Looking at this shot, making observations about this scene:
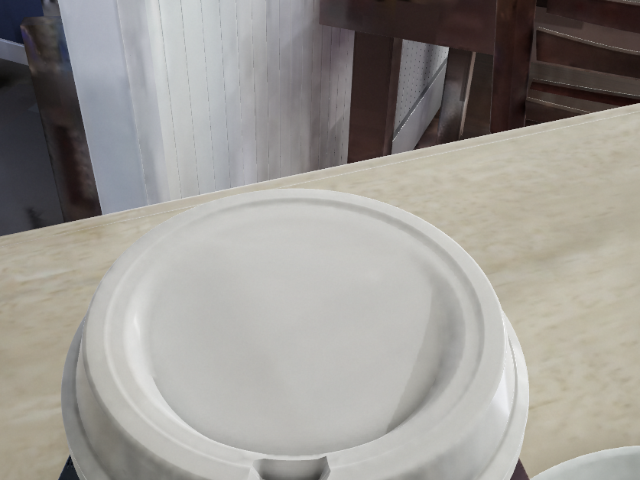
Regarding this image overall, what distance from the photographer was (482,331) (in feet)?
0.46

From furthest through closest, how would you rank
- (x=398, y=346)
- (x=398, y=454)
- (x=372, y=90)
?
(x=372, y=90) > (x=398, y=346) > (x=398, y=454)

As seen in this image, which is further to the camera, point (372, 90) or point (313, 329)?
point (372, 90)

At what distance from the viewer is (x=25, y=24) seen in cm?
77.3

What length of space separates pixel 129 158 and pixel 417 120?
1349 mm

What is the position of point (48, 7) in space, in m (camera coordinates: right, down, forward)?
(-0.587, -0.504, 1.608)

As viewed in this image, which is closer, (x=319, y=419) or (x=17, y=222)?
(x=319, y=419)

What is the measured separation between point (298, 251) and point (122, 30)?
0.60 metres

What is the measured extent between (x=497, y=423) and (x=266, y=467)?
4.1cm

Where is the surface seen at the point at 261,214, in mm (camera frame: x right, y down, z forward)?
(-13, -6, 166)

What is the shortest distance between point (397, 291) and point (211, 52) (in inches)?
31.41

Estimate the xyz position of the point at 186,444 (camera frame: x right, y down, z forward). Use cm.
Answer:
(-2.1, 3.2, 12.0)

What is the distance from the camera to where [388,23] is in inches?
43.27

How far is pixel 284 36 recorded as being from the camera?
1084mm

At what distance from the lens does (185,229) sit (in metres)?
0.16

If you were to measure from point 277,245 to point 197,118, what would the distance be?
2.574 ft

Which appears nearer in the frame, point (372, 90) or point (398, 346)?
point (398, 346)

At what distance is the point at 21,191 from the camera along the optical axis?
190.1 cm

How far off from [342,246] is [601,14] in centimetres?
71.5

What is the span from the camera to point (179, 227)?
161 millimetres

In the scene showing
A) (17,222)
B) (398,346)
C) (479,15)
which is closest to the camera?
(398,346)

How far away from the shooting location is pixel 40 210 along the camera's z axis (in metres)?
1.84

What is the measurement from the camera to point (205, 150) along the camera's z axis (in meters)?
0.96
